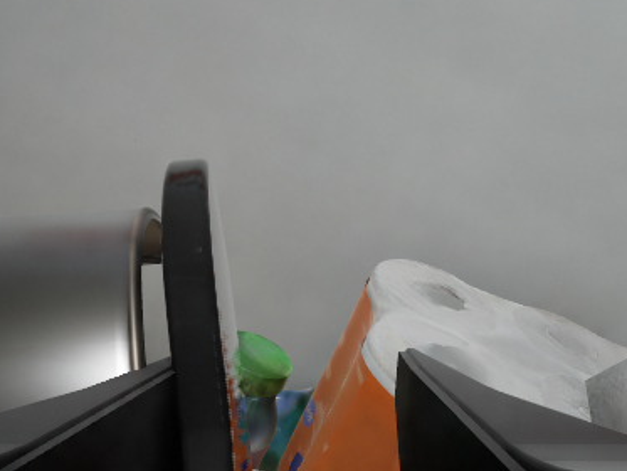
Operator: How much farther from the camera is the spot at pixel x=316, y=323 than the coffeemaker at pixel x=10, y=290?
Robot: About 69.1 cm further away.
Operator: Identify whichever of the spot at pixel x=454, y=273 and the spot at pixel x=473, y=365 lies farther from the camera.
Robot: The spot at pixel x=454, y=273 is farther.
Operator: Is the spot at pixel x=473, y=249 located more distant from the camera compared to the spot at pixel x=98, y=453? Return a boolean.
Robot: True
